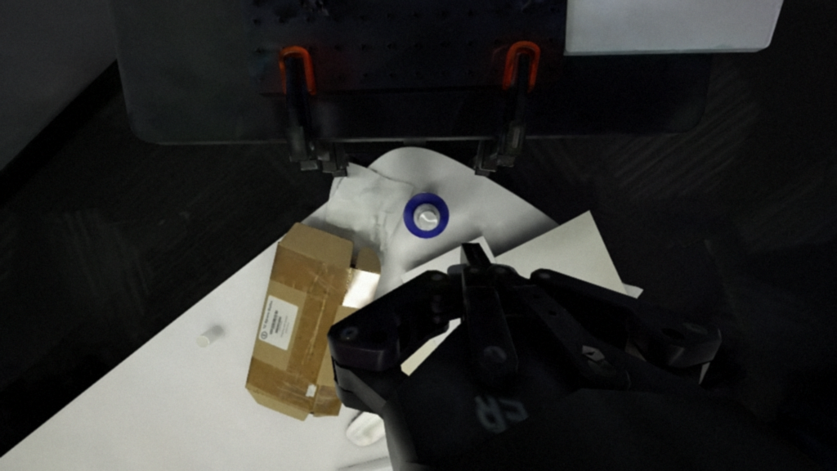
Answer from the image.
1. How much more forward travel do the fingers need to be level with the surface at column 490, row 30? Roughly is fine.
14 cm
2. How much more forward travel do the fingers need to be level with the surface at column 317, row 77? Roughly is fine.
14 cm
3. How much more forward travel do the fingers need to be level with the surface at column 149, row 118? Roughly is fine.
15 cm
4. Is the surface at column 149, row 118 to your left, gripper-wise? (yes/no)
yes
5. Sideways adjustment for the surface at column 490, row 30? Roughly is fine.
right 4 cm
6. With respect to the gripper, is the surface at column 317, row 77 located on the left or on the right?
left
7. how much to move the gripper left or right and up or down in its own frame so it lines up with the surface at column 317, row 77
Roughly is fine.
left 13 cm; up 13 cm
